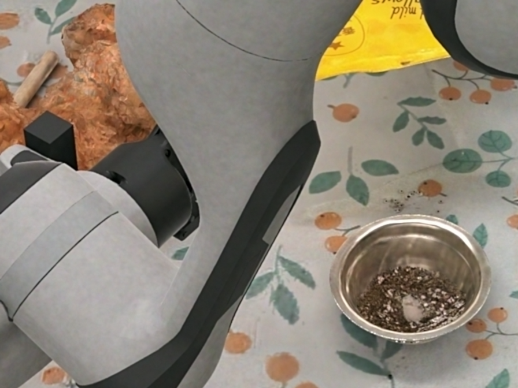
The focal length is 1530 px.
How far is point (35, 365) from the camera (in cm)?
100.4
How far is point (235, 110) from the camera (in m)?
0.776
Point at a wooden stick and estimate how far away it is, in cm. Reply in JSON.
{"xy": [23, 99], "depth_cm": 149.1}
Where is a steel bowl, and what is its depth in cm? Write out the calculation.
Pixel: (389, 237)
Edge pixels: (341, 310), (480, 245)
Size in the image = √((480 - 341)² + (310 - 245)²) = 153 px
Actual size ≈ 13.4 cm
Depth = focal length · actual size / size in the image = 1530 · 13.4 / 153 = 134.0 cm
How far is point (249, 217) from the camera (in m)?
0.822
